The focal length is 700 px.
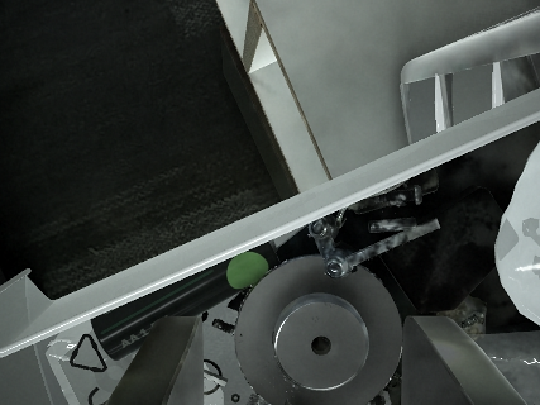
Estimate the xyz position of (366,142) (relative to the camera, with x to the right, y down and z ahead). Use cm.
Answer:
(4.1, -2.6, 30.3)

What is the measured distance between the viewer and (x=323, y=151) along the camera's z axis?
30.2 centimetres

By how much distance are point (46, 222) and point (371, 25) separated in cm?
88.3

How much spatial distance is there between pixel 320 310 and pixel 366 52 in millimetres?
157

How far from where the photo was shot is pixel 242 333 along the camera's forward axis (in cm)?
17.9

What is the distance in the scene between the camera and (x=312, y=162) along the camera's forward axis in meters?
0.60

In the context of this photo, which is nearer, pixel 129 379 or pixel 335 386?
pixel 129 379

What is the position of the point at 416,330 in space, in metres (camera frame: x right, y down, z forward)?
(0.020, 0.017, 0.095)

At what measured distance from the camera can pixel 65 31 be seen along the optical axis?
3.455ft

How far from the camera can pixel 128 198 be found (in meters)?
1.09

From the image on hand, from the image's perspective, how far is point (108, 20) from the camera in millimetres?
1055

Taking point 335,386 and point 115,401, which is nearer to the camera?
point 115,401

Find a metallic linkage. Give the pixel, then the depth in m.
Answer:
(323,233), 0.176 m

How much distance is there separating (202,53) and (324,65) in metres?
0.80

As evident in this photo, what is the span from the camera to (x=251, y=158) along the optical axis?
1089 millimetres

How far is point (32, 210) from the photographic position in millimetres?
1080

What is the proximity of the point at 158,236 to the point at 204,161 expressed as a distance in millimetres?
137

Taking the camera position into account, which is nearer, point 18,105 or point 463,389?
point 463,389
